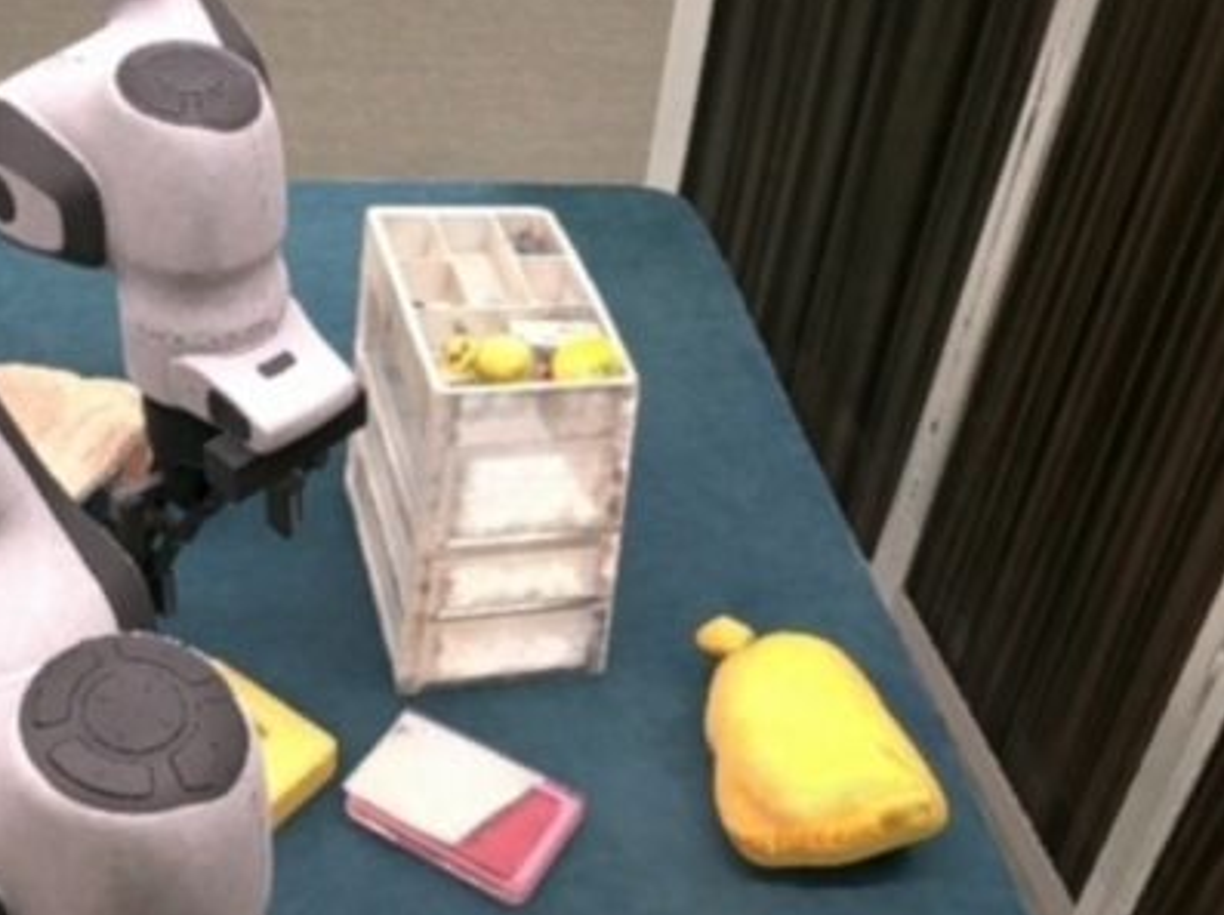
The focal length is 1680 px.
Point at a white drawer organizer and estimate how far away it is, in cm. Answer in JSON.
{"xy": [470, 586], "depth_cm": 106.5}
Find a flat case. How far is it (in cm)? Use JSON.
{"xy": [476, 833], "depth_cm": 98.9}
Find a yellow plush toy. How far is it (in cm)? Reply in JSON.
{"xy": [864, 787], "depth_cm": 98.2}
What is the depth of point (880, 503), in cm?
218.6
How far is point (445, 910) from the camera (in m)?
0.970
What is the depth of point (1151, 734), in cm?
165.9
